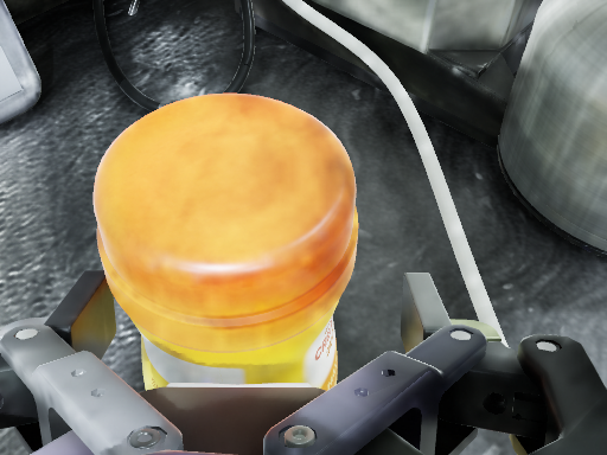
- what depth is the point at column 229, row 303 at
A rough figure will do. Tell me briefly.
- Somewhere near 17 cm.
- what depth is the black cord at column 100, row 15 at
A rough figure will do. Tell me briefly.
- Somewhere near 51 cm.
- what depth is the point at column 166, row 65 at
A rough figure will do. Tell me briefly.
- Somewhere near 49 cm.
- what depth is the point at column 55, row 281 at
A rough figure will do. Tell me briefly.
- Somewhere near 36 cm.
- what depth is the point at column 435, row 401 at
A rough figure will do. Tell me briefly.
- Somewhere near 14 cm.
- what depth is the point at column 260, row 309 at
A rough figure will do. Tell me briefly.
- Somewhere near 17 cm.
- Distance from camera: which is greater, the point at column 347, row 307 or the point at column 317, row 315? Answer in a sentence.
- The point at column 347, row 307 is the more distant one.
